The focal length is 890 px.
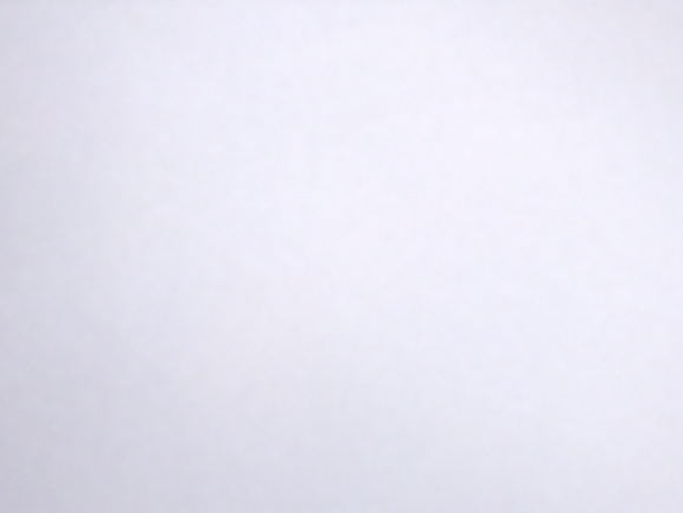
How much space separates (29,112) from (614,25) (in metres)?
0.292

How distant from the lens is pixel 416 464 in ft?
1.197

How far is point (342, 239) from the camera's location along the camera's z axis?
1.321 feet

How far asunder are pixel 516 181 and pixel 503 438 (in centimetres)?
12.0

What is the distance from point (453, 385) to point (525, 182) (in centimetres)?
10.4

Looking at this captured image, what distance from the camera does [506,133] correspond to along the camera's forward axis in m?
0.425

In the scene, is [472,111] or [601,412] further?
[472,111]

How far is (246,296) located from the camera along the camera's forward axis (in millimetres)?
392

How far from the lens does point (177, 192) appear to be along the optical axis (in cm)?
41.0

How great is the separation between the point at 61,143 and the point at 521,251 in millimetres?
220

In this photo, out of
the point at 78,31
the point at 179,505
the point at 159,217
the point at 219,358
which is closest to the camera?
the point at 179,505

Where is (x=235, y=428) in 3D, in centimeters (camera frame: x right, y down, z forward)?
(-4.4, 7.1, 37.0)

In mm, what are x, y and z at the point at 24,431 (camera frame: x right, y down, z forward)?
(-131, 72, 368)

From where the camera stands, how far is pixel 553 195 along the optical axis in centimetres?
41.3

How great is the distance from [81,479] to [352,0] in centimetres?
26.3

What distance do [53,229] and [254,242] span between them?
0.298 ft

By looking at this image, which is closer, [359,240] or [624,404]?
[624,404]

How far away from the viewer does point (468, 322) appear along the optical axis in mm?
389

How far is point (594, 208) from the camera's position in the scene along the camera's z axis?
41.0 centimetres

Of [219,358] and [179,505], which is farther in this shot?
[219,358]

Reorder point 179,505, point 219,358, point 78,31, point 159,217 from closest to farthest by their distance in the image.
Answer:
1. point 179,505
2. point 219,358
3. point 159,217
4. point 78,31

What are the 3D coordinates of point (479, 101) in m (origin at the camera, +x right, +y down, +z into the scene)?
(0.067, -0.075, 0.431)

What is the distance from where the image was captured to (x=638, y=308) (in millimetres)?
392
